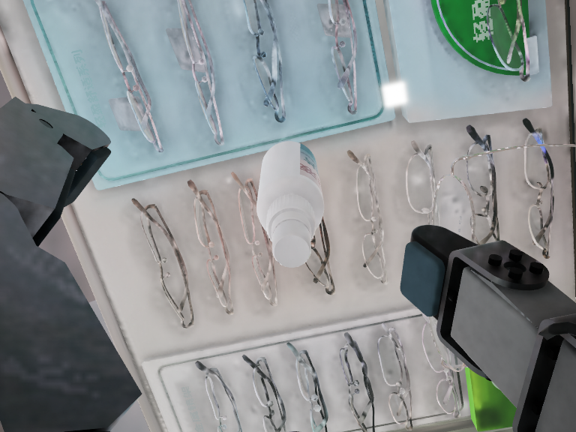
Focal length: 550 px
From where the camera sits, does the thin metal eyeglasses seen at (454,217) lie nearer than the surface at (455,288)?
(A) No (B) Yes

A

From this vantage point, how far off is the surface at (70,379)?
(A) 7.4 cm (B) 4.2 cm

A

i need the depth for the surface at (35,354)
(A) 1.6 cm (B) 7.3 cm (C) 3.4 cm

B

